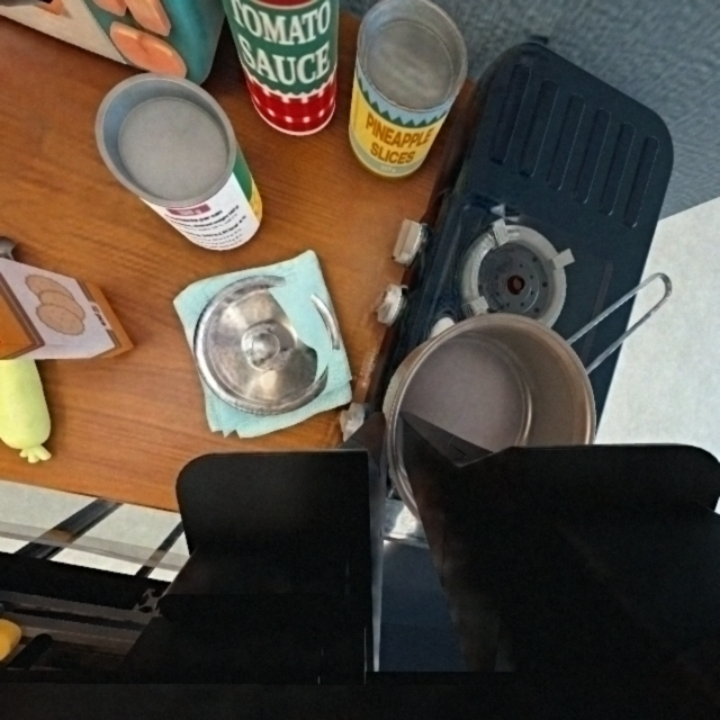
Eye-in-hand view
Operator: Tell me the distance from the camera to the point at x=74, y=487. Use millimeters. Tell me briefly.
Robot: The depth is 169 mm.
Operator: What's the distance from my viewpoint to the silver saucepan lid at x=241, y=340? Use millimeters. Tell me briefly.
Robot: About 166 mm from the camera.
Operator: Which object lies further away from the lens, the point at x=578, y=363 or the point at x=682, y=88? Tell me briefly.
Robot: The point at x=682, y=88, it's more distant.
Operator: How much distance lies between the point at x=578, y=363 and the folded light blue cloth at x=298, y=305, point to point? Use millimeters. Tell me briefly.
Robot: The distance is about 160 mm.
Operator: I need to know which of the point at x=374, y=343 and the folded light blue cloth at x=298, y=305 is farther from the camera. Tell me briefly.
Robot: Looks like the point at x=374, y=343.
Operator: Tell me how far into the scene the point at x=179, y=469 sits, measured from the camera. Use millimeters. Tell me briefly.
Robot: Looks like 179 mm.
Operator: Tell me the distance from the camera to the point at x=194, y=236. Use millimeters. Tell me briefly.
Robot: 158 mm or so.
